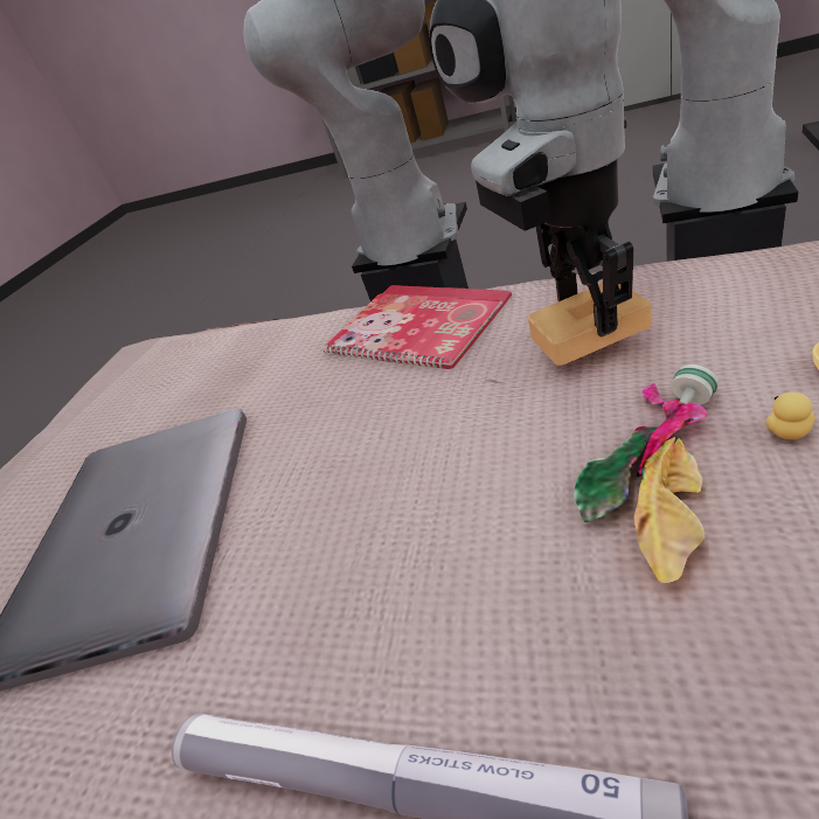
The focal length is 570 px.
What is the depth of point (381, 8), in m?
0.75
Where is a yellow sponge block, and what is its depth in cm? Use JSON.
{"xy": [573, 330], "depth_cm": 58.3}
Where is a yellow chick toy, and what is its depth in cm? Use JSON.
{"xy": [790, 423], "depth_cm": 45.9}
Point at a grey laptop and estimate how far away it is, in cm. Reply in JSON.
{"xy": [99, 541], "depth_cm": 59.0}
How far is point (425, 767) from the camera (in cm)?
32.6
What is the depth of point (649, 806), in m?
0.28
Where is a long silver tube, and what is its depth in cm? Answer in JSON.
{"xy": [633, 818], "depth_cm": 28.3}
